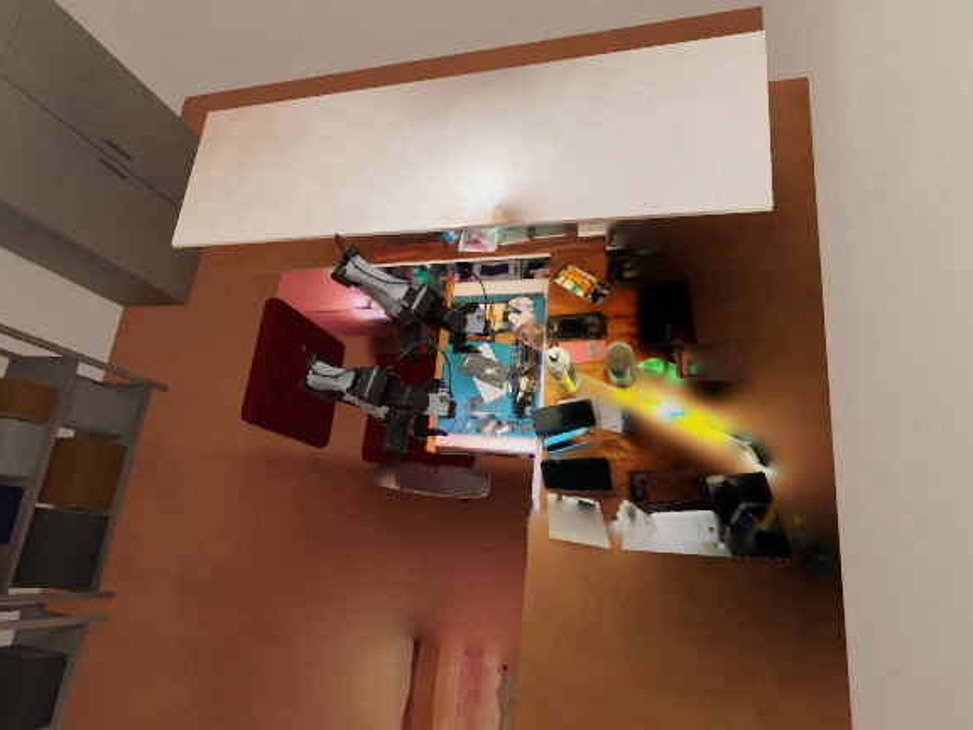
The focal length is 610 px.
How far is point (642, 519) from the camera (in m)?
1.533
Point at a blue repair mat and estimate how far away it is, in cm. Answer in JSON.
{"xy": [462, 384], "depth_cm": 190.8}
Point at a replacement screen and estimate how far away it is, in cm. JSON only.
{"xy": [495, 374], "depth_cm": 187.1}
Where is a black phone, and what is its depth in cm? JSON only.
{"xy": [585, 413], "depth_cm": 165.5}
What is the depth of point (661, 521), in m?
1.519
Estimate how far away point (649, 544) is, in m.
1.511
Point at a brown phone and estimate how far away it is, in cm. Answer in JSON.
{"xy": [646, 480], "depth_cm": 155.4}
